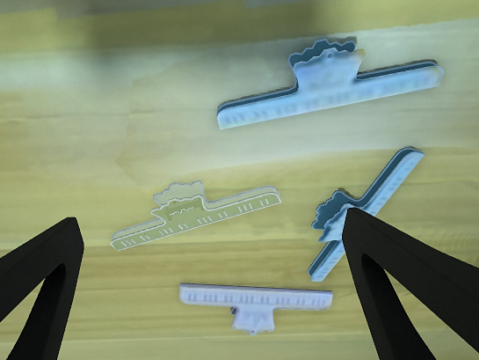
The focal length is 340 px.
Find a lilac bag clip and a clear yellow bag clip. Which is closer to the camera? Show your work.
Lilac bag clip: at (246, 304), depth: about 32.0 cm
Clear yellow bag clip: at (176, 202), depth: about 24.8 cm
Depths: 24.8 < 32.0
Closer: clear yellow bag clip
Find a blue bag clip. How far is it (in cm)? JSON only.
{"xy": [376, 197], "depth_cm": 25.8}
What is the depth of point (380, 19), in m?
0.204
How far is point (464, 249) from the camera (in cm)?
29.8
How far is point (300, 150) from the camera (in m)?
0.248
